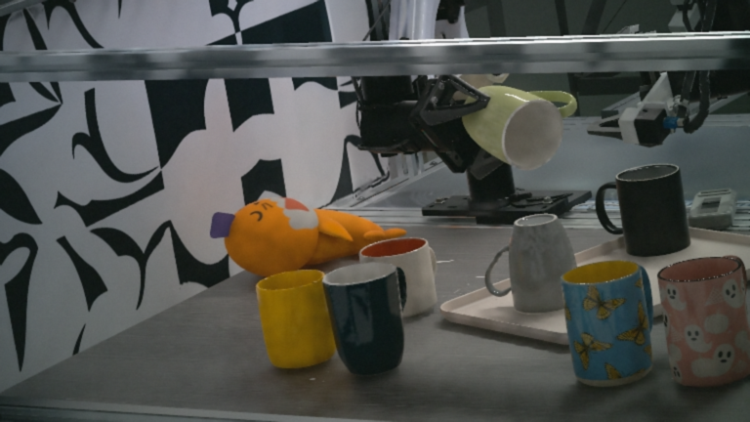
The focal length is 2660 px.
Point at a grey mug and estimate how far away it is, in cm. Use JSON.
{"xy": [540, 281], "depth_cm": 309.2}
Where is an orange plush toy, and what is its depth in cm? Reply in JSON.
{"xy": [291, 238], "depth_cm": 344.3}
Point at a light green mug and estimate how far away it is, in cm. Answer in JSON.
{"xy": [522, 146], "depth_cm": 302.2}
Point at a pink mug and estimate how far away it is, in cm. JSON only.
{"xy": [719, 289], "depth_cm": 272.0}
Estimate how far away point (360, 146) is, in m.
3.13
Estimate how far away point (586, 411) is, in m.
2.74
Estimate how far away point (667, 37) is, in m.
2.47
